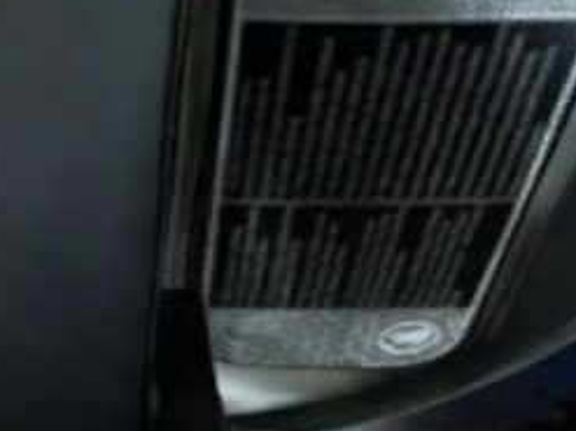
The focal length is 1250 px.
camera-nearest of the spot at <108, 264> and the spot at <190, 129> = The spot at <108, 264>
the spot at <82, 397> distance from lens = 0.134 m
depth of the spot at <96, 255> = 0.124 m
